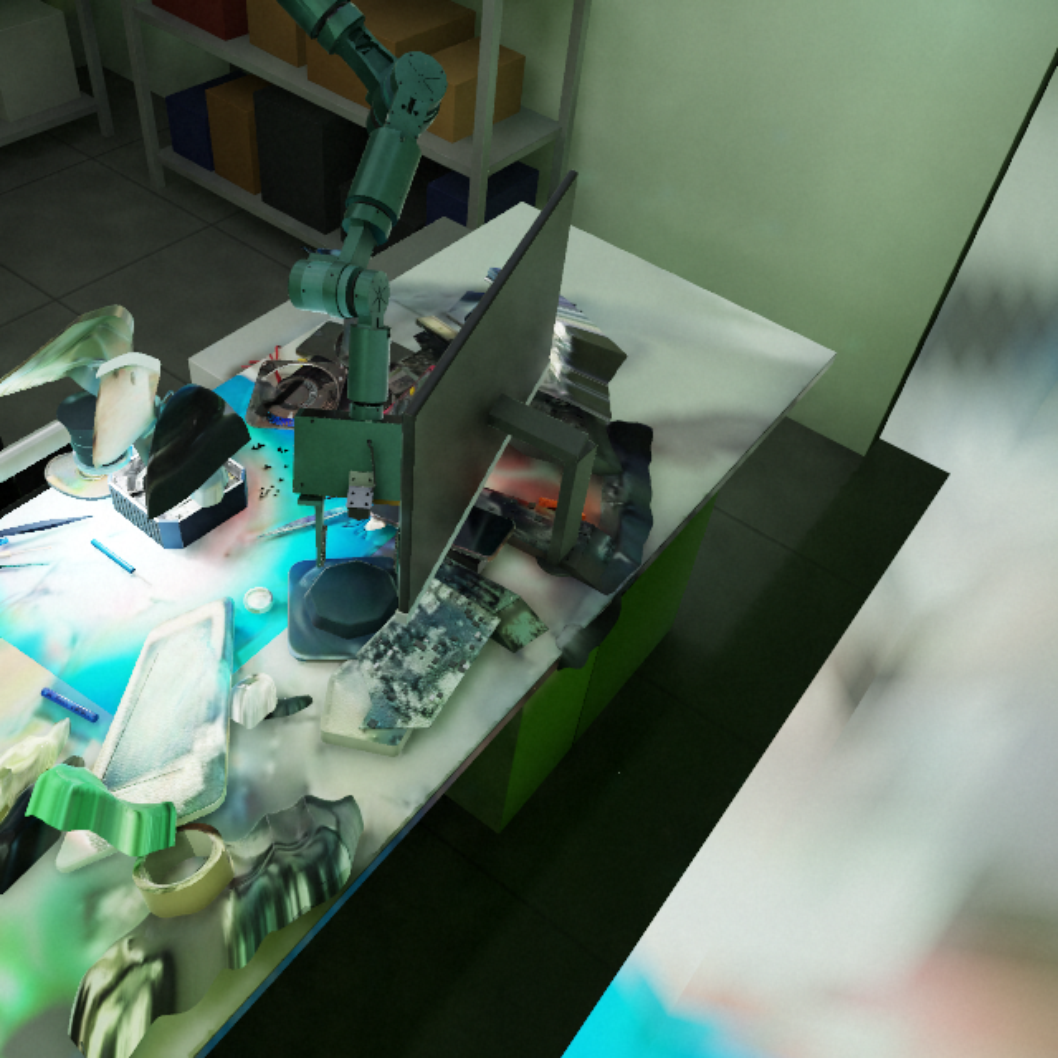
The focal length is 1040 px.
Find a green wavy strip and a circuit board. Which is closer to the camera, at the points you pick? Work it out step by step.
Green wavy strip: at (109, 815), depth ≈ 91.4 cm
Circuit board: at (415, 695), depth ≈ 107.4 cm
Depths: 91.4 < 107.4
Closer to the camera: green wavy strip
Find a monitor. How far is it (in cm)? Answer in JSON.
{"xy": [458, 447], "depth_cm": 102.7}
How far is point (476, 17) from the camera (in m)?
2.626
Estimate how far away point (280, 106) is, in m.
2.707
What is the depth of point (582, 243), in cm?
175.4
